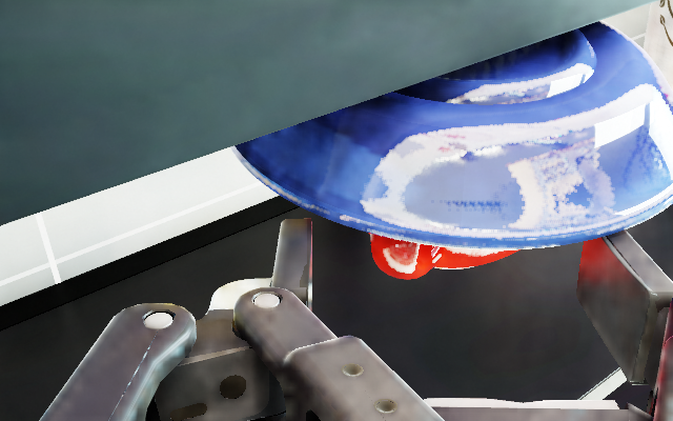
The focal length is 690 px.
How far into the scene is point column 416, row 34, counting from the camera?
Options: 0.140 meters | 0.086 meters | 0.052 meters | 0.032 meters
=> 0.140 meters
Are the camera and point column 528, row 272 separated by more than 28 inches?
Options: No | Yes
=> No
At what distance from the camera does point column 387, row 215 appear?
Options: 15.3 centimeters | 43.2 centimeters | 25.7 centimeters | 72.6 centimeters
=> 15.3 centimeters
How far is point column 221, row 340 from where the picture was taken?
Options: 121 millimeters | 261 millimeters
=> 121 millimeters
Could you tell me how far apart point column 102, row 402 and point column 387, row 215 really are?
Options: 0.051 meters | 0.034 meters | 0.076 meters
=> 0.076 meters
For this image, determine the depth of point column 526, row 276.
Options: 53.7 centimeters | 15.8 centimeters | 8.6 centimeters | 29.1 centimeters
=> 53.7 centimeters
